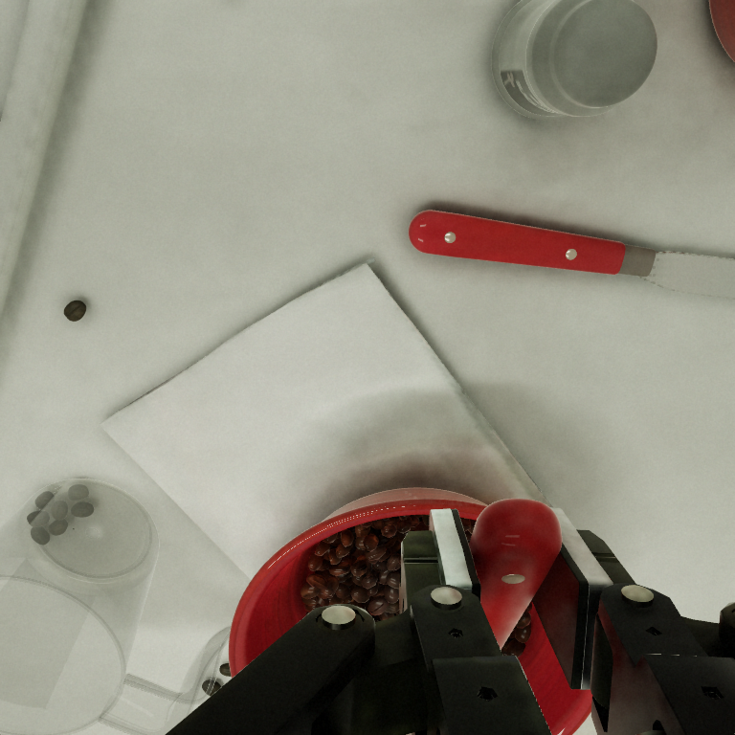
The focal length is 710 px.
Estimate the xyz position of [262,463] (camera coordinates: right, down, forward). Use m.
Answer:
(-0.049, 0.045, 0.330)

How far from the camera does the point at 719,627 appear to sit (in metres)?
0.118

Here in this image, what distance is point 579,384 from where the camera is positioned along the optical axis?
31.9cm

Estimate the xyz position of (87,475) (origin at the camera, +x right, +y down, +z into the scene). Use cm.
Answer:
(-13.2, 5.1, 33.7)

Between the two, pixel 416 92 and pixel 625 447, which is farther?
pixel 625 447

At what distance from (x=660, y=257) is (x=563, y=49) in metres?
0.120

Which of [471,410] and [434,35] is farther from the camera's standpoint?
[471,410]

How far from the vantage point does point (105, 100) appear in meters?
0.272

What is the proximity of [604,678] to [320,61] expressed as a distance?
0.753ft

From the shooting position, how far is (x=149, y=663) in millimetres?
382

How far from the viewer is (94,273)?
0.298 metres

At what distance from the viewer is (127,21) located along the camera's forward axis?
26.1cm

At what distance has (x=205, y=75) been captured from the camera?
269 millimetres

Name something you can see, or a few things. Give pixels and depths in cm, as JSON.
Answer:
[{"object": "knife", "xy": [664, 267], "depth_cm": 29.4}, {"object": "small shaker", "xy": [617, 51], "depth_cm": 20.1}]

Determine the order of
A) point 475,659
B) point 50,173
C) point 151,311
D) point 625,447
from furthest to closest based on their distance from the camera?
point 625,447, point 151,311, point 50,173, point 475,659

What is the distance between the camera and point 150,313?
1.002 ft

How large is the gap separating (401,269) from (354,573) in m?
0.142

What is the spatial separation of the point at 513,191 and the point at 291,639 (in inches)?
8.66
